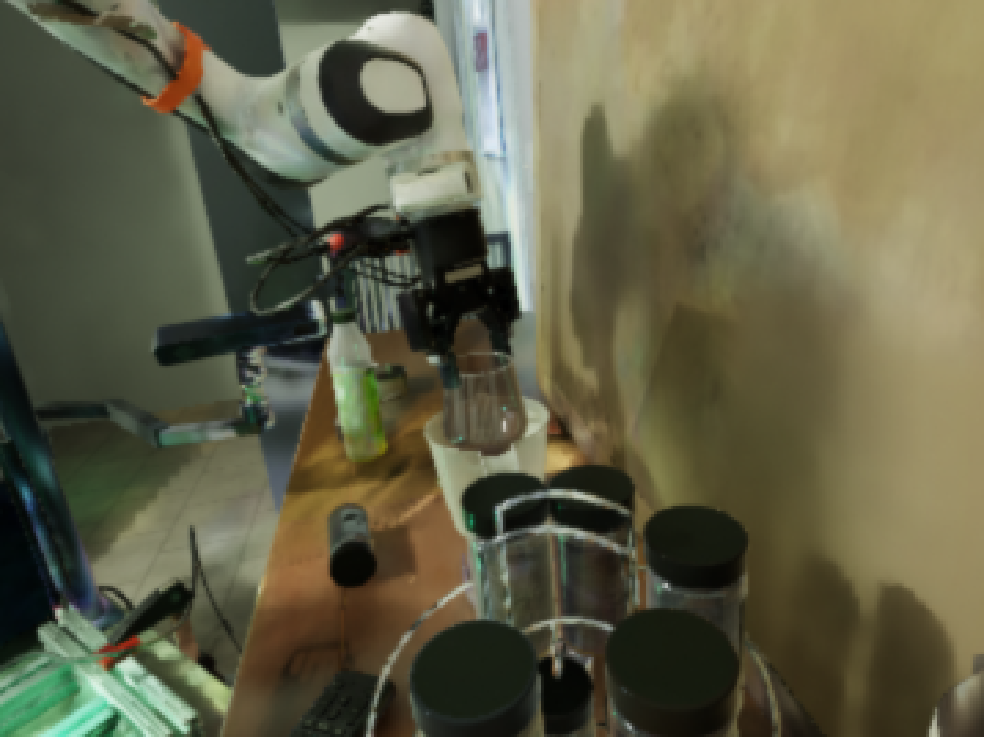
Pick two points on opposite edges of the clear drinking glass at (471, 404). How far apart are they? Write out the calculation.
Physical size ≈ 8.4 cm
Edges: (443, 404), (524, 404)
Size in the image = 524 - 443 = 81 px
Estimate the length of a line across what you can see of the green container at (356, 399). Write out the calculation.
Physical size ≈ 21.5 cm
Edges: (341, 308), (367, 461)
Size in the image = √((367 - 341)² + (461 - 308)²) = 155 px
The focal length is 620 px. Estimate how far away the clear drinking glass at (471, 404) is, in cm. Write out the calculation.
Distance = focal length · physical size / size in the image = 620 · 8.4 / 81 = 64.3 cm
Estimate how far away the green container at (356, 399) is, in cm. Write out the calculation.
Distance = focal length · physical size / size in the image = 620 · 21.5 / 155 = 86.0 cm
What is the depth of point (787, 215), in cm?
37.3
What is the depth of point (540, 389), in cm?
105.8
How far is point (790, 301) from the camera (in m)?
0.377
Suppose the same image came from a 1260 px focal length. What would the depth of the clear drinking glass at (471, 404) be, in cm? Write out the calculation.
Distance = focal length · physical size / size in the image = 1260 · 8.4 / 81 = 130.7 cm
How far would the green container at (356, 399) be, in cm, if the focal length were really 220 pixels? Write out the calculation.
Distance = focal length · physical size / size in the image = 220 · 21.5 / 155 = 30.5 cm
